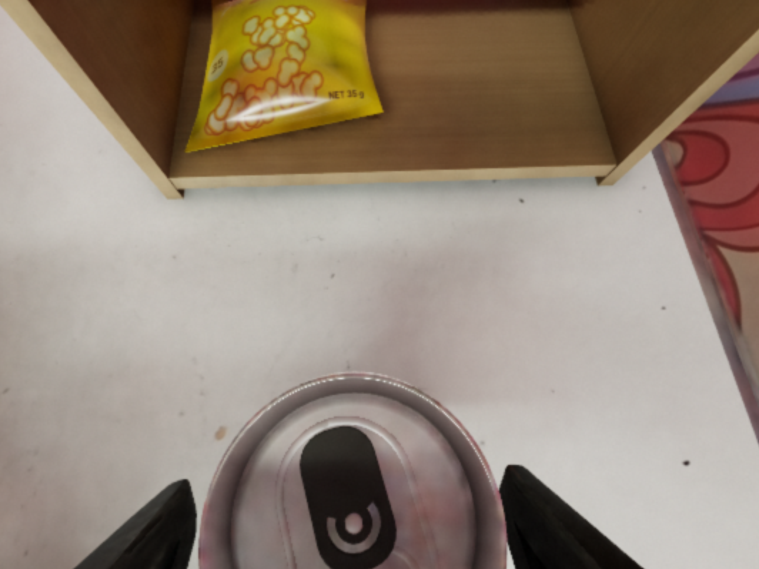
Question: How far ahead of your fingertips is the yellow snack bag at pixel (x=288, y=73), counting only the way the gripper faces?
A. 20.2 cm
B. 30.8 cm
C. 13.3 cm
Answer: A. 20.2 cm

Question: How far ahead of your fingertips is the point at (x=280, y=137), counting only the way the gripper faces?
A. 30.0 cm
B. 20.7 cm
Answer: B. 20.7 cm

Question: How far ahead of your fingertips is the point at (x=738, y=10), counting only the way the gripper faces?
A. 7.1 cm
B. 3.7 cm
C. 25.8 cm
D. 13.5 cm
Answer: D. 13.5 cm

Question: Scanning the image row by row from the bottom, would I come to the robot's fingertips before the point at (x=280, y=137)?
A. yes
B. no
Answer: A. yes

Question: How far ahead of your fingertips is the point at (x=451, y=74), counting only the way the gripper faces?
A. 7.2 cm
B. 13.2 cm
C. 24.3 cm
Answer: C. 24.3 cm

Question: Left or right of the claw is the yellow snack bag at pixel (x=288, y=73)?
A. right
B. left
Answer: B. left

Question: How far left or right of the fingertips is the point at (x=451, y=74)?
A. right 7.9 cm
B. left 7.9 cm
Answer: A. right 7.9 cm

